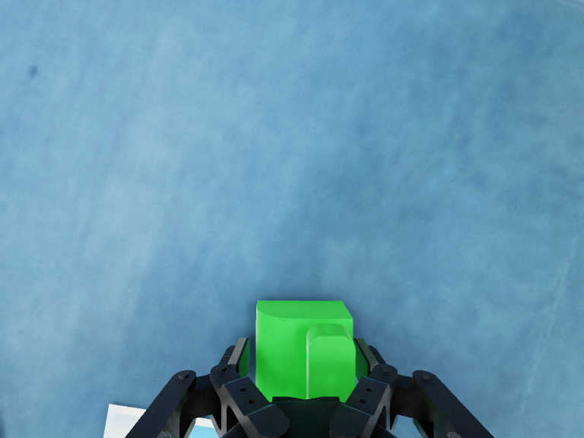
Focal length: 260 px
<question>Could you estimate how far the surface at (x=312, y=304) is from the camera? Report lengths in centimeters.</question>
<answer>18.8 centimetres</answer>
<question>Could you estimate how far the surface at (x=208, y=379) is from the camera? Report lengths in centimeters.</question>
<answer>14.1 centimetres</answer>
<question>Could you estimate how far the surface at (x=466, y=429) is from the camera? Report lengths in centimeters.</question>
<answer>10.1 centimetres</answer>
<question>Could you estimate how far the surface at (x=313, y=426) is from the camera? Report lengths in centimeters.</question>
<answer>10.3 centimetres</answer>
